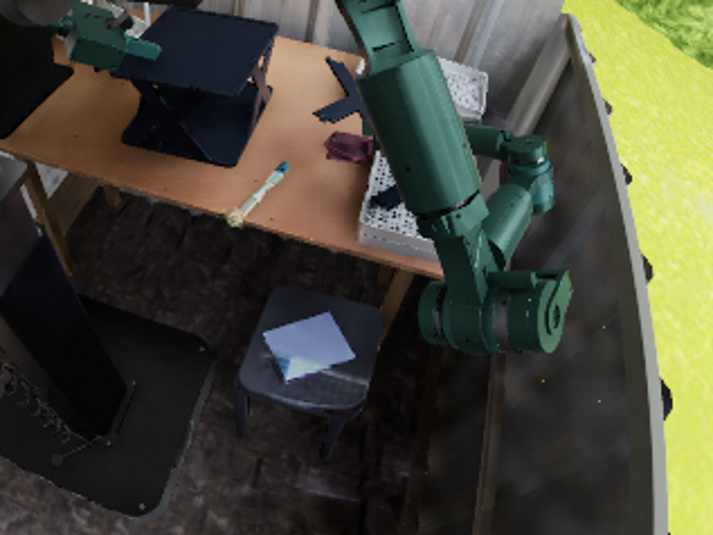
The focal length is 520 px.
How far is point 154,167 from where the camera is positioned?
2.955ft

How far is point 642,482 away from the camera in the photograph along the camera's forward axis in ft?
1.48

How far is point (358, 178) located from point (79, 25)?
573 mm

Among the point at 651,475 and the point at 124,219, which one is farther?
the point at 124,219

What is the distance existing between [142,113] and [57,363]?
0.53 m

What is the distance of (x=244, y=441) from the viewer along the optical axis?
1.46 metres

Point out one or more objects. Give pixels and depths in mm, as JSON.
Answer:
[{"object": "purple cloth", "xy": [347, 142], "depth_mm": 1008}, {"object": "paintbrush", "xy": [239, 212], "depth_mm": 859}, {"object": "large dark rack", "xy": [187, 100], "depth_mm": 811}, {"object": "grey plastic stool", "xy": [309, 396], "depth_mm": 1115}, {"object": "flat paper packet", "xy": [289, 349], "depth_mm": 1159}]

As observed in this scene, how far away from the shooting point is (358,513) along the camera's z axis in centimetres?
139.5

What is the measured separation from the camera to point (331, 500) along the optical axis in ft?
4.61

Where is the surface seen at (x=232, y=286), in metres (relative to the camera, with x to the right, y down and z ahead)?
(-0.429, 0.070, 1.761)

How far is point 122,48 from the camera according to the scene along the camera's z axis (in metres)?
0.69

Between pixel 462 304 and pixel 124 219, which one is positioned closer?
pixel 462 304

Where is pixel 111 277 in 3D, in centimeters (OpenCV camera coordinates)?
(-86.5, 4.8, 168.5)

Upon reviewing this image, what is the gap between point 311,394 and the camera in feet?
3.67

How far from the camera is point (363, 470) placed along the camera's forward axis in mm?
1473

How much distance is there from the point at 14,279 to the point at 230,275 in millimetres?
1205

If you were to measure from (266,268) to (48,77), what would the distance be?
3.353 feet

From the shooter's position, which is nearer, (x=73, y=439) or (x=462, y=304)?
(x=462, y=304)
